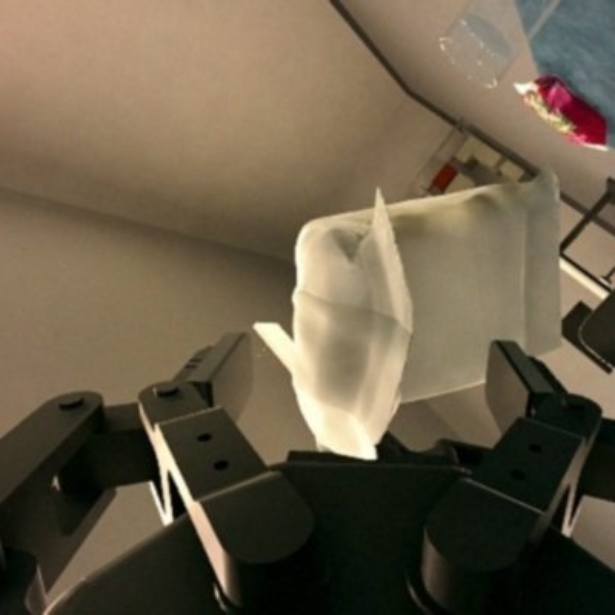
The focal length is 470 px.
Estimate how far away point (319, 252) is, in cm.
17.2
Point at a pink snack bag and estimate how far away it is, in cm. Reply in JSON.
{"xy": [540, 97], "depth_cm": 64.2}
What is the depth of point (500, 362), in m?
0.138
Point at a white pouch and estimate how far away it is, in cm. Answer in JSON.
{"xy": [442, 266], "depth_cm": 21.2}
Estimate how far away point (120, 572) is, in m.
0.062
